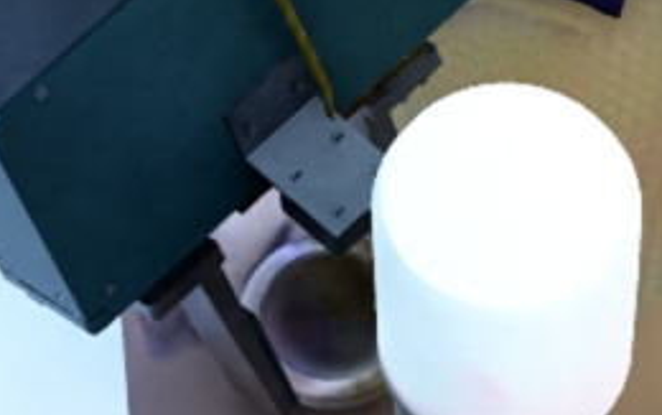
Find the distance between the surface at (85, 278) and the camera. -> Approximately 1.30 m.
How far away from the viewer does the surface at (571, 337) sit? -> Approximately 1.20 m.
What distance is the surface at (141, 59) from the camera at? -> Approximately 1.28 m.
what depth is the surface at (602, 44) at -> Approximately 1.45 m.
How far away from the viewer does the surface at (276, 148) sit? -> Approximately 1.32 m.
How far from the surface at (169, 319) is the surface at (602, 44)? -> Approximately 0.16 m.
What distance separates the surface at (571, 337) from the surface at (141, 59)? -> Approximately 0.15 m.
